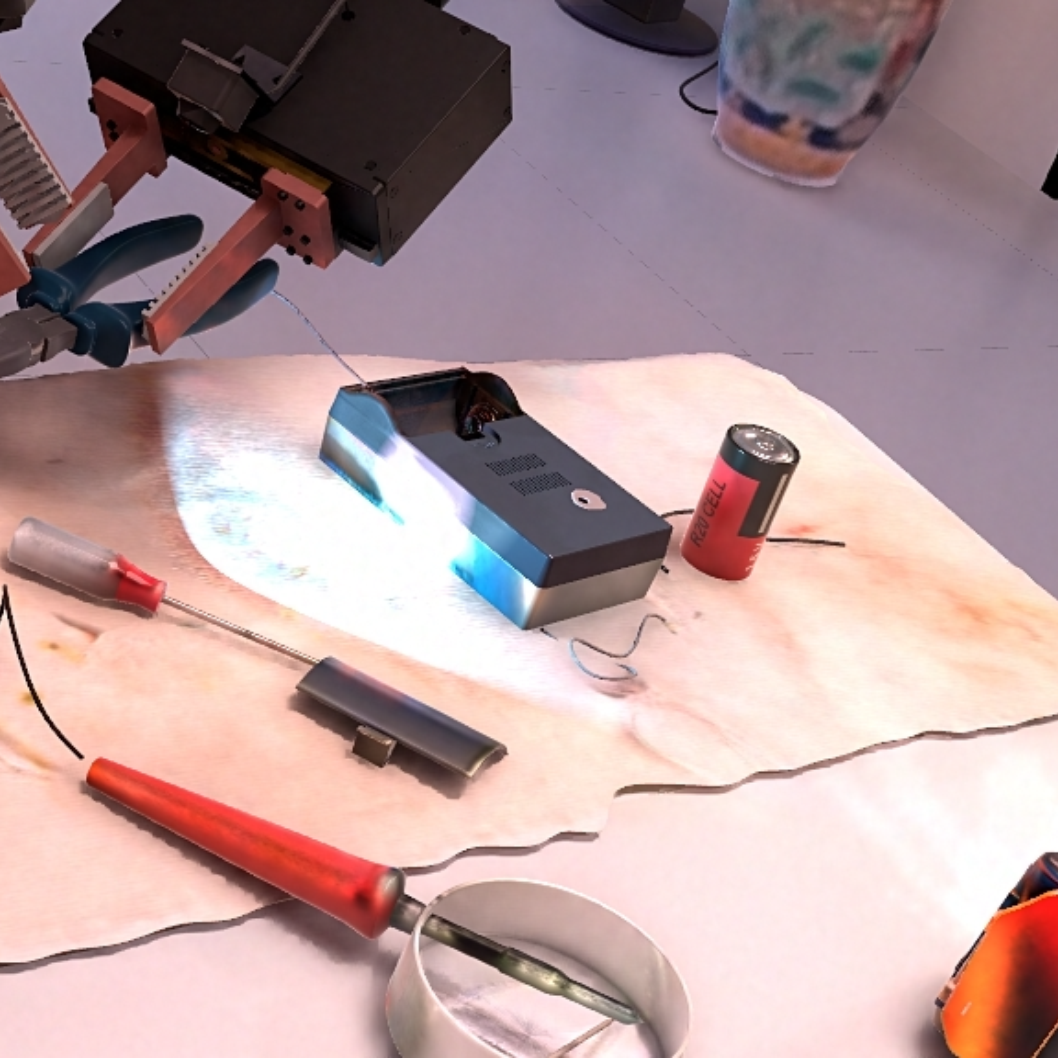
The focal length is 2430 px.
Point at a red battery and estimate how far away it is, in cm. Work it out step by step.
Position in the image: (728, 524)
Endpoints: (708, 574), (770, 429)
Apparent size = √((770 − 708)² + (574 − 429)²) = 158 px
Real size ≈ 6.4 cm
Depth = focal length × real size / apparent size = 2430 × 6.4 / 158 = 98.4 cm
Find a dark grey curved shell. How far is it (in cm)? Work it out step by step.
Position in the image: (359, 693)
Endpoints: (299, 682), (475, 773)
Apparent size = √((475 − 299)² + (773 − 682)²) = 198 px
Real size ≈ 6.9 cm
Depth = focal length × real size / apparent size = 2430 × 6.9 / 198 = 84.7 cm
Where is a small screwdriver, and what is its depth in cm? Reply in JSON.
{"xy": [90, 572], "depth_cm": 84.7}
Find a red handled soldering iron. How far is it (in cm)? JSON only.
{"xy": [202, 818], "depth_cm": 74.6}
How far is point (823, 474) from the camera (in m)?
1.106
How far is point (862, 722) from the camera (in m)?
0.932
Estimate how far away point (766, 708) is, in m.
0.921
